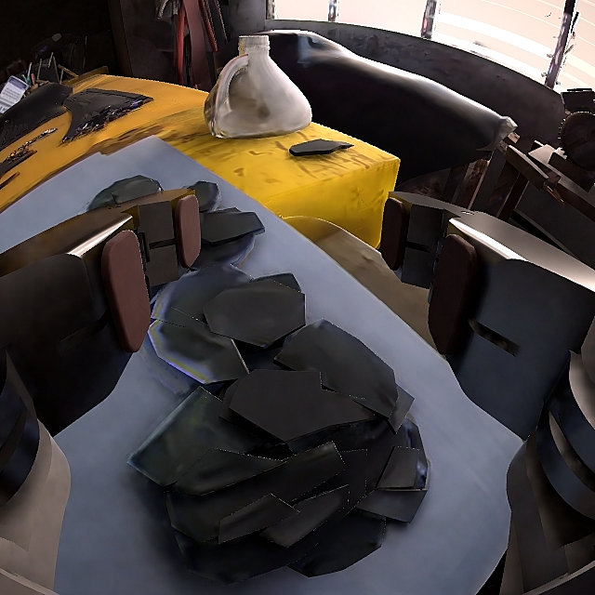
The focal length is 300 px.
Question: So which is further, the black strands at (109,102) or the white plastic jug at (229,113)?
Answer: black strands

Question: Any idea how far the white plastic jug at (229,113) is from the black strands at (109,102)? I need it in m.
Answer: 0.494

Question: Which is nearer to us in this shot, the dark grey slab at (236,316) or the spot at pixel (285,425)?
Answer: spot at pixel (285,425)

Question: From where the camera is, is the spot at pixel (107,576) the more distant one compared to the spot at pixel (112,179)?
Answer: no

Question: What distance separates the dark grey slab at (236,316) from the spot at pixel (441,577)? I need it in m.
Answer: 0.186

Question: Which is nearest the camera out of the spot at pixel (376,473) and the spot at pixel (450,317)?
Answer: spot at pixel (450,317)

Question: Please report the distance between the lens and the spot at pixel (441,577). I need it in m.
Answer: 0.095

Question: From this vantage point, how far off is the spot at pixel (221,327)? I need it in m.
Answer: 0.161

